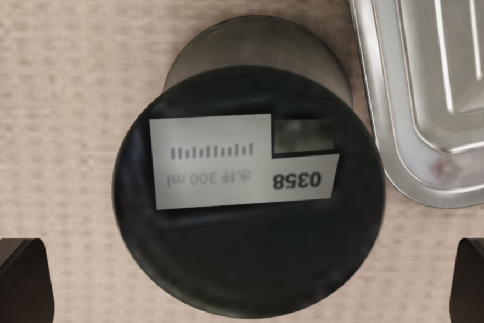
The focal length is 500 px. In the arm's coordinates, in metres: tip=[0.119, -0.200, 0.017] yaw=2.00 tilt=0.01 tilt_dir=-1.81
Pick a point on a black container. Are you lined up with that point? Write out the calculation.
Black container: at (297, 169)
Where the gripper would land: (255, 196)
Error right in the image ≈ 0.012 m
Error up in the image ≈ 0.008 m
Image right, in the arm's axes = (cos(yaw), sin(yaw)) = (cos(2.00), sin(2.00)) = (-0.416, 0.909)
Image up, in the arm's axes = (-sin(yaw), cos(yaw)) = (-0.909, -0.416)
Move = error right × image right + error up × image up = 0.012 × (-0.416, 0.909) + 0.008 × (-0.909, -0.416) = (-0.012, 0.008) m
New position = tip + move = (0.119, -0.200) + (-0.012, 0.008) = (0.107, -0.192) m
Length of the move = √((-0.012)² + 0.008²) = 0.014 m
Lined up (within 0.02 m)? 0.014 < 0.02, so yes
